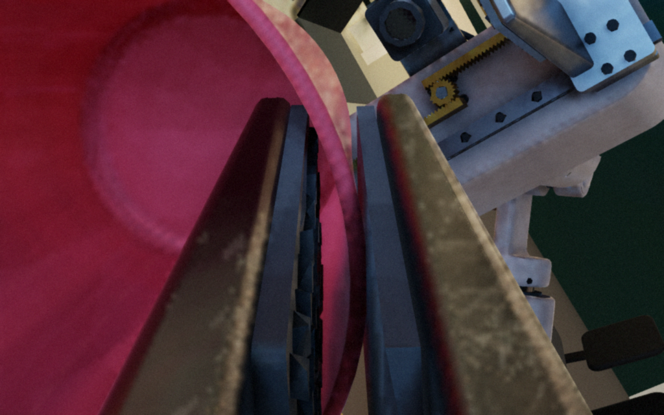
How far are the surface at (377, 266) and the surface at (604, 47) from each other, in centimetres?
22
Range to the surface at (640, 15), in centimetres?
26
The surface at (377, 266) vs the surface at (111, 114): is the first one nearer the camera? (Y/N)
Y.
